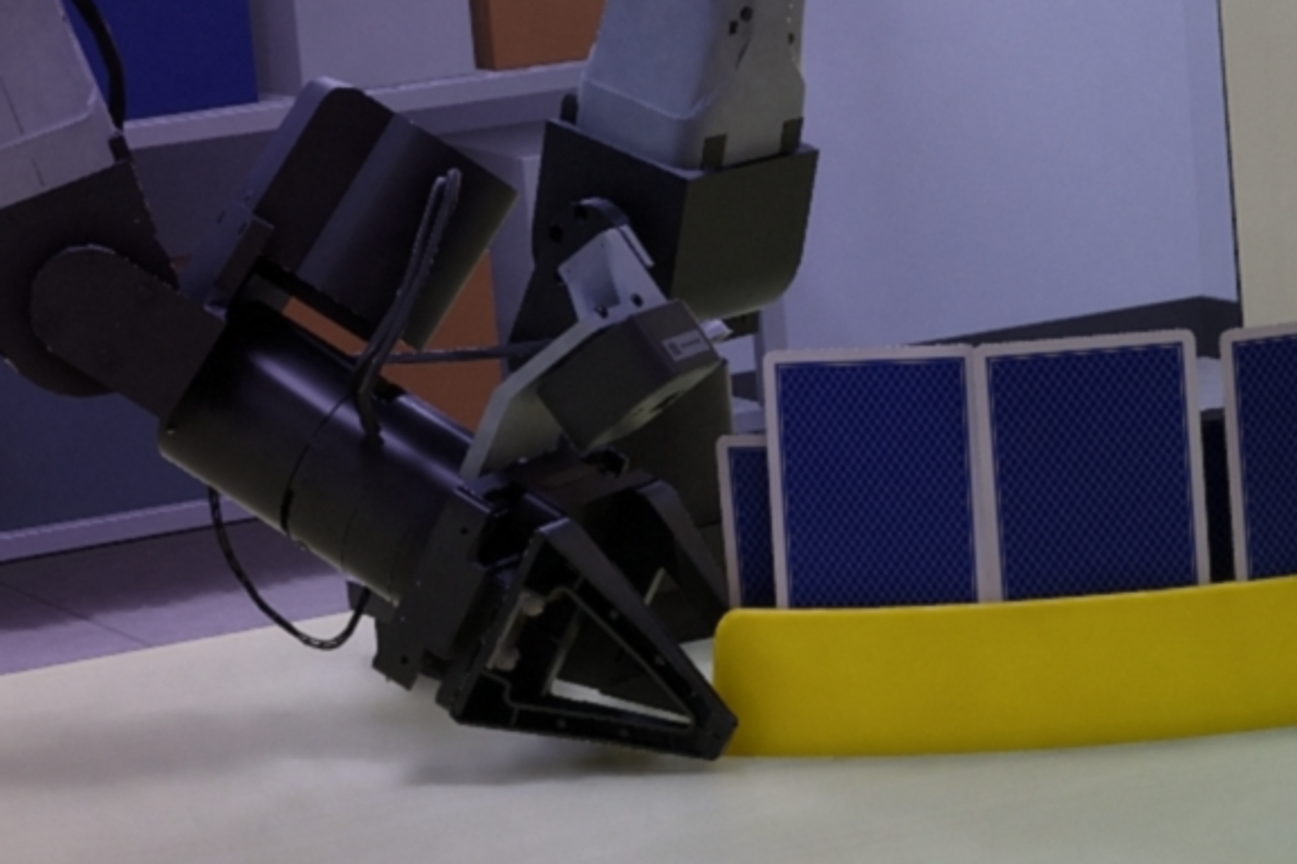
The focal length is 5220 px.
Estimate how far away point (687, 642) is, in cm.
172.1
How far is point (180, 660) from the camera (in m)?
1.764
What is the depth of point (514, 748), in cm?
159.1
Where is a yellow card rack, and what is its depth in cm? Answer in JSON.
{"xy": [1250, 669], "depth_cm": 152.4}
